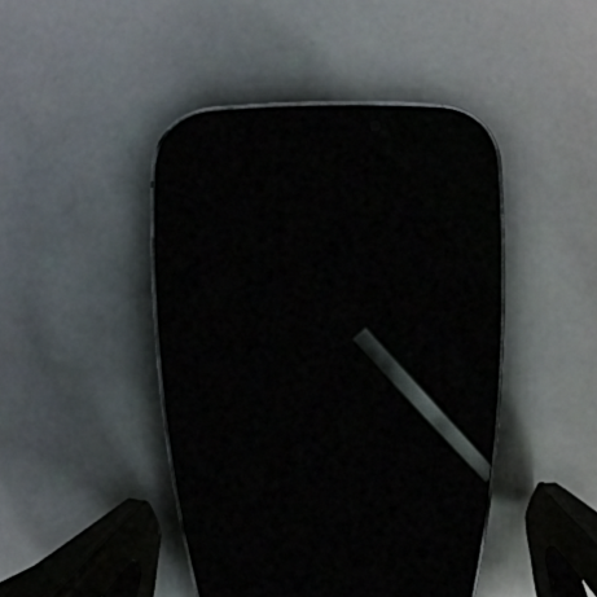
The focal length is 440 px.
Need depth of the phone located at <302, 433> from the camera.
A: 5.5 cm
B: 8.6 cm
B

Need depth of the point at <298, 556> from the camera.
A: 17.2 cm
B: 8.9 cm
B

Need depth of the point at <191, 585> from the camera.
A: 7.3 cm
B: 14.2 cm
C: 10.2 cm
C

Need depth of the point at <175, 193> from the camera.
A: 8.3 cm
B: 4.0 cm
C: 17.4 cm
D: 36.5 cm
A

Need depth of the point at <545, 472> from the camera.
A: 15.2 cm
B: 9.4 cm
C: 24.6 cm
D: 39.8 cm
B

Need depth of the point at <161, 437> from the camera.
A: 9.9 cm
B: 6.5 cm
A

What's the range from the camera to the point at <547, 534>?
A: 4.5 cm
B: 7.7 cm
B

